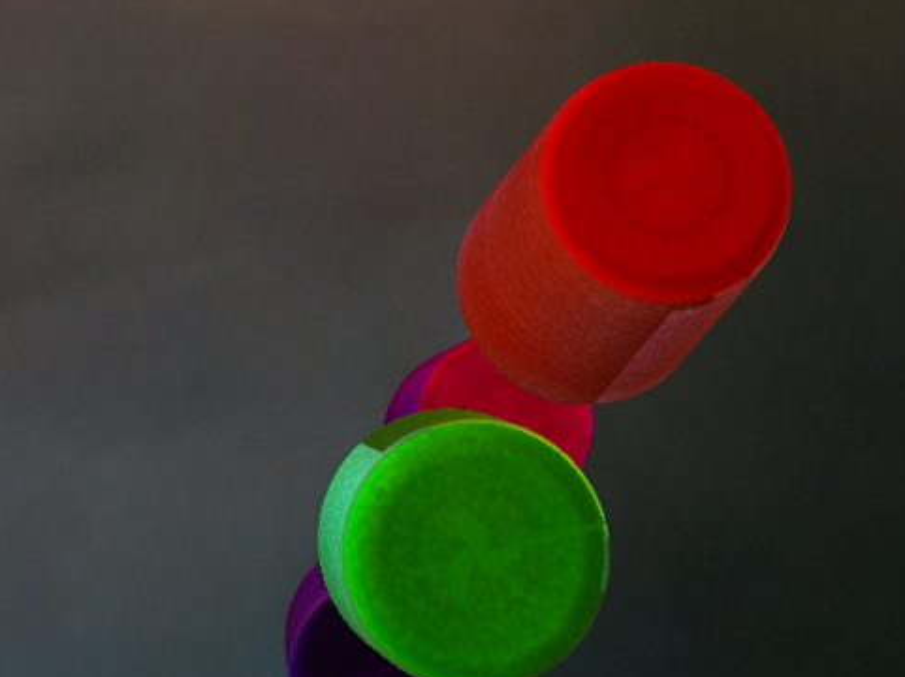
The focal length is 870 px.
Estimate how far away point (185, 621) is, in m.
0.331
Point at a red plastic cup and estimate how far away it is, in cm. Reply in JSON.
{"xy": [582, 247], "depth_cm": 17.7}
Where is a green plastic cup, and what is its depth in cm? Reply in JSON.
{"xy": [499, 506], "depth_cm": 17.1}
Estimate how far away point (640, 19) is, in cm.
36.0
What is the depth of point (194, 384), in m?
0.343
